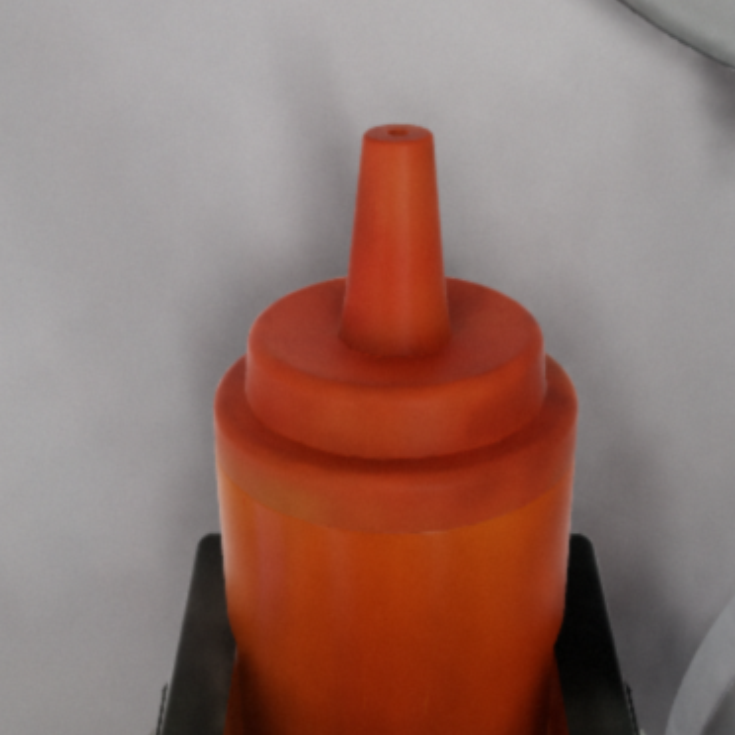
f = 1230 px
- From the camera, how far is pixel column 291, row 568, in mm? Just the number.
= 111
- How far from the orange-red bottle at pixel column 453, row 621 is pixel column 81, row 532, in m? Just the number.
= 0.078
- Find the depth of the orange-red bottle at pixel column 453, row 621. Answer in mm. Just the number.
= 111
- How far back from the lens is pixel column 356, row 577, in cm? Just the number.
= 10.8
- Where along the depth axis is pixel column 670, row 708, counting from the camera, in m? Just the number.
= 0.179
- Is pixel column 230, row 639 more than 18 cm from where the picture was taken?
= No.
